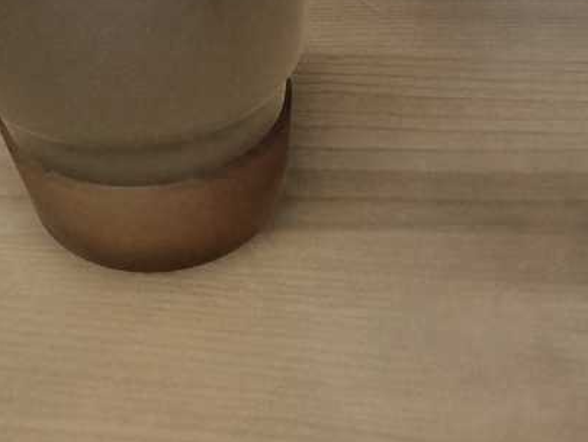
distance from camera to the surface at (x=144, y=109) in centimeters? Answer: 11 cm or so.
Say the depth of the surface at (x=121, y=368). I need it in centimeters. Answer: Its depth is about 13 cm.
How big is the depth gap between the surface at (x=527, y=10) and the surface at (x=67, y=44) in centimeters? Answer: Roughly 13 cm.
If you measured from the camera, would the surface at (x=558, y=210) or the surface at (x=288, y=345) be closer? Answer: Going with the surface at (x=288, y=345).
How much distance separates the camera from the surface at (x=552, y=118) in centimeters? Answer: 19 cm or so.
how far between the surface at (x=527, y=10) and the surface at (x=67, y=44)
I need it in centimeters. Answer: About 19 cm, straight-line.
